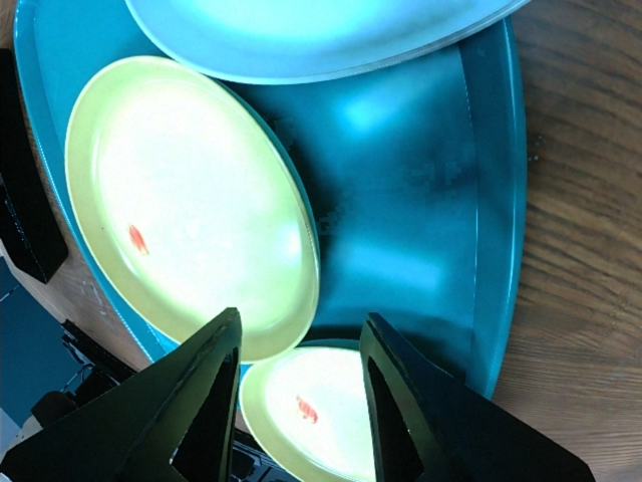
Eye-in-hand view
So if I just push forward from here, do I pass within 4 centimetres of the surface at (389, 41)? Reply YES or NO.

NO

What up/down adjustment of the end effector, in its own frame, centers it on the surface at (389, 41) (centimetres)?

8.6 up

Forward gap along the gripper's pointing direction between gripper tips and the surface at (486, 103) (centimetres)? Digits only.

2.0

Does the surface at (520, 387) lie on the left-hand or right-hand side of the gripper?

right

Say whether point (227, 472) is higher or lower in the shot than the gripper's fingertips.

lower

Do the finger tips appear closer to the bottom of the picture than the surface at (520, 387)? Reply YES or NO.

NO

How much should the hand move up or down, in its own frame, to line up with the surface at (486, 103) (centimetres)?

7.1 up

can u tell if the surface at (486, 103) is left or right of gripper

right

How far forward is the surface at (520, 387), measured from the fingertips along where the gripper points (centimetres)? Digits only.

1.2

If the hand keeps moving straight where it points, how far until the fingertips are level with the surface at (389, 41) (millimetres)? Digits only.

20

